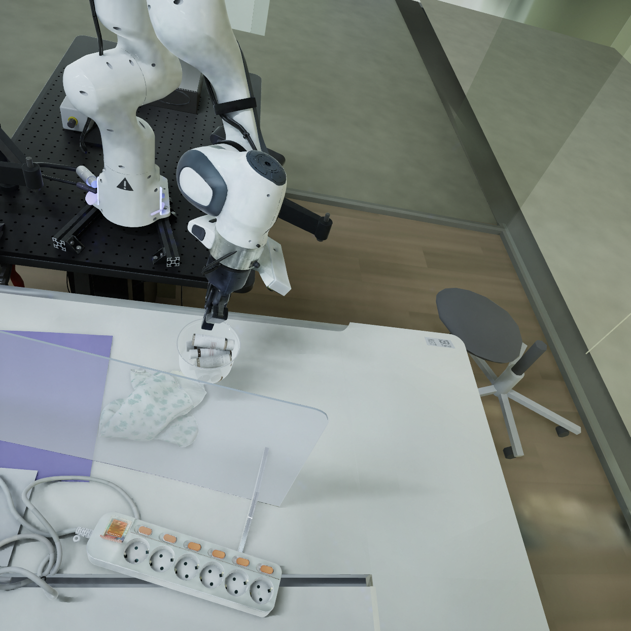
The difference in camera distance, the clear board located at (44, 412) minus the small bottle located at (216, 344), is -17.5 cm.
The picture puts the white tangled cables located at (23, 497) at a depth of 78.4 cm.
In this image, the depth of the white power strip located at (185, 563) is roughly 80.0 cm.
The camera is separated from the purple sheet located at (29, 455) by 87.3 cm.
